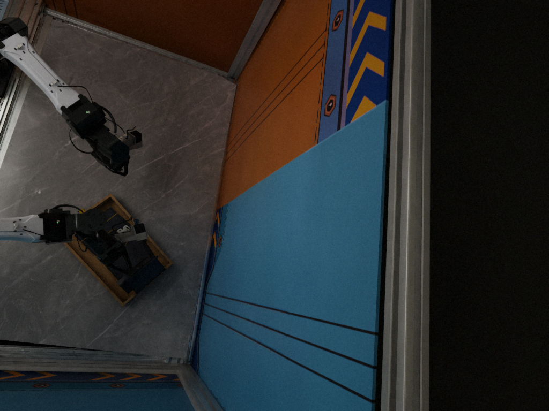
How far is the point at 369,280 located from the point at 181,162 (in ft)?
3.35

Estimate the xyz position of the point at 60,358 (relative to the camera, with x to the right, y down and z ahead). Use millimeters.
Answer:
(-668, 477, 1044)

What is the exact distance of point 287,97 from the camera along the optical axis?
0.86 metres

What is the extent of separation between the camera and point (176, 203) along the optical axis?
1.26 metres

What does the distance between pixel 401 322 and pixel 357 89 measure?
389 millimetres

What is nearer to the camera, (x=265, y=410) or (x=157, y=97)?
(x=265, y=410)

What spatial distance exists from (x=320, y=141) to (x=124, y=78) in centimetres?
97.5

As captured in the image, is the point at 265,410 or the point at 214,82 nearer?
the point at 265,410

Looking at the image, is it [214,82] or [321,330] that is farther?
[214,82]

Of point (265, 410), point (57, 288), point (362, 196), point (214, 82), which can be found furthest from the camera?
point (214, 82)

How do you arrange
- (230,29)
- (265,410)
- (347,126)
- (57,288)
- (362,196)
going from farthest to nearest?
1. (230,29)
2. (57,288)
3. (265,410)
4. (347,126)
5. (362,196)

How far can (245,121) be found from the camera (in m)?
1.20

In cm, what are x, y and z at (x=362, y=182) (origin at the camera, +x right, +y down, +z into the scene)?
(12.8, -3.4, 48.8)

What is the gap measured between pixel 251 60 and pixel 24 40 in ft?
2.50

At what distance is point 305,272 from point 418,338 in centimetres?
28.0

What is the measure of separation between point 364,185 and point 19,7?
140.0cm

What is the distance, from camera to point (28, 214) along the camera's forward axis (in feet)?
3.51

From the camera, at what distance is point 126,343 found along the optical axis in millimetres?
1110

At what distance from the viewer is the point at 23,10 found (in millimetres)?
1177

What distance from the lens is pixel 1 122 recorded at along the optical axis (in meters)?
1.09

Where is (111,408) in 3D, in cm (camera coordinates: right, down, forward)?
(-39.7, 49.5, 81.5)

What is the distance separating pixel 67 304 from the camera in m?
1.07

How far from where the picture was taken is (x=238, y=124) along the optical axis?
1.28m
